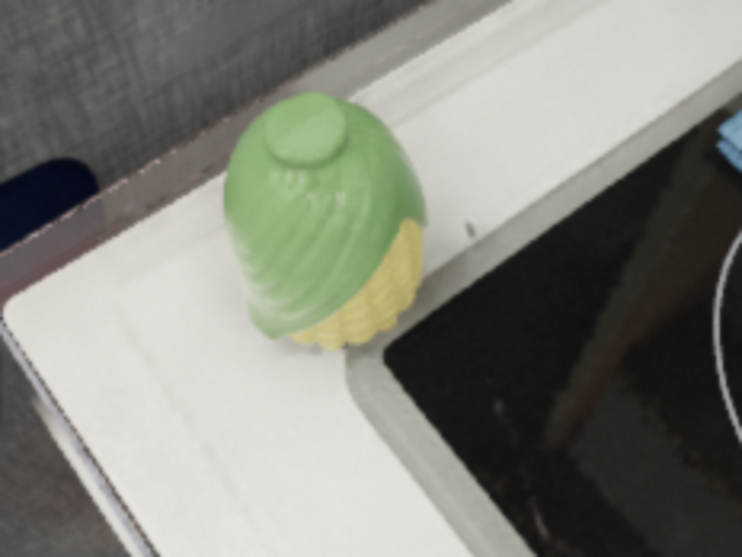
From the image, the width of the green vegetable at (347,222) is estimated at four centimetres.
